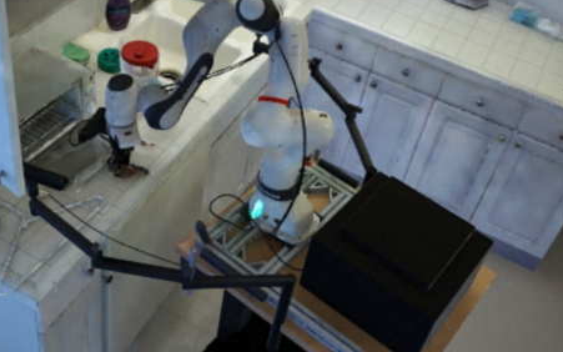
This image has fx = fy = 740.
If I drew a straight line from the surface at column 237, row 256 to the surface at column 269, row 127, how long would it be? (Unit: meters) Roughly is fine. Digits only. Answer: 0.4
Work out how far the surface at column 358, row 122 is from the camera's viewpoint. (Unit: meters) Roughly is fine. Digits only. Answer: 3.4
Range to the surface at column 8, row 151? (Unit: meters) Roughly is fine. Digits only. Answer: 1.5
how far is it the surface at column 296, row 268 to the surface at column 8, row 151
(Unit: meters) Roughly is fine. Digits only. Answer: 0.9
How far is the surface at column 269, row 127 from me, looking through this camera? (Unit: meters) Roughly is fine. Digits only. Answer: 2.0
